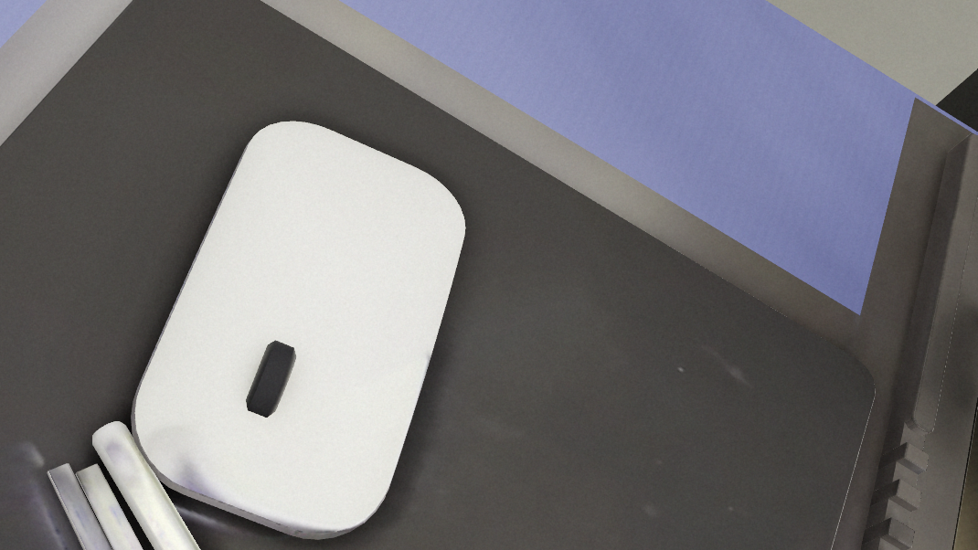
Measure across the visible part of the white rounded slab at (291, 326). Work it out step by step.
Real size ≈ 5.8 cm
Opposite edges: (184, 280), (422, 384)
Apparent size = √((422 - 184)² + (384 - 280)²) = 260 px
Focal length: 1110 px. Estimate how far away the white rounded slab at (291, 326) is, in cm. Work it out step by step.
Depth = focal length · real size / apparent size = 1110 · 5.8 / 260 = 24.8 cm
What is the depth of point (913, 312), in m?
0.341
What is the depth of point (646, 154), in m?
0.336
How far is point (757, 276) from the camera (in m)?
0.328
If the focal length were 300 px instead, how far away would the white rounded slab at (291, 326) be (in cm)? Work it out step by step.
Depth = focal length · real size / apparent size = 300 · 5.8 / 260 = 6.7 cm
